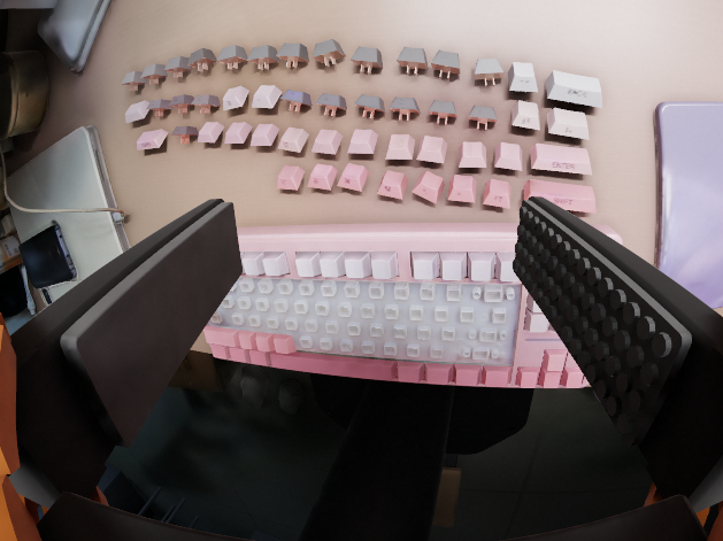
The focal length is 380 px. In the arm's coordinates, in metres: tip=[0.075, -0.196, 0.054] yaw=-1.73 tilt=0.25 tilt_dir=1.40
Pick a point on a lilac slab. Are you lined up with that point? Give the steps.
Lilac slab: at (706, 126)
Going straight down, the gripper lands at: (433, 154)
Error right in the picture ≈ 0.196 m
Error up in the picture ≈ 0.044 m
Picture right, in the arm's axes = (cos(yaw), sin(yaw)) = (cos(-1.73), sin(-1.73)) = (-0.159, -0.987)
Picture up, in the arm's axes = (-sin(yaw), cos(yaw)) = (0.987, -0.159)
Move = error right · picture right + error up · picture up = 0.196 · (-0.159, -0.987) + 0.044 · (0.987, -0.159) = (0.012, -0.200) m
Target = tip + move = (0.075, -0.196) + (0.012, -0.200) = (0.087, -0.396) m
Length of the move = √(0.012² + (-0.200)²) = 0.200 m
Lined up (within 0.02 m)? 0.200 ≥ 0.02, so no
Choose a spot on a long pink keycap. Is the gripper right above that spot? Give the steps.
Long pink keycap: at (213, 338)
Going straight down, the gripper lands at: (433, 154)
Error right in the picture ≈ -0.198 m
Error up in the picture ≈ -0.169 m
Picture right, in the arm's axes = (cos(yaw), sin(yaw)) = (cos(-1.73), sin(-1.73)) = (-0.159, -0.987)
Picture up, in the arm's axes = (-sin(yaw), cos(yaw)) = (0.987, -0.159)
Move = error right · picture right + error up · picture up = -0.198 · (-0.159, -0.987) + (-0.169) · (0.987, -0.159) = (-0.135, 0.222) m
Target = tip + move = (0.075, -0.196) + (-0.135, 0.222) = (-0.060, 0.026) m
Length of the move = √((-0.135)² + 0.222²) = 0.260 m
Lined up (within 0.02 m)? 0.260 ≥ 0.02, so no
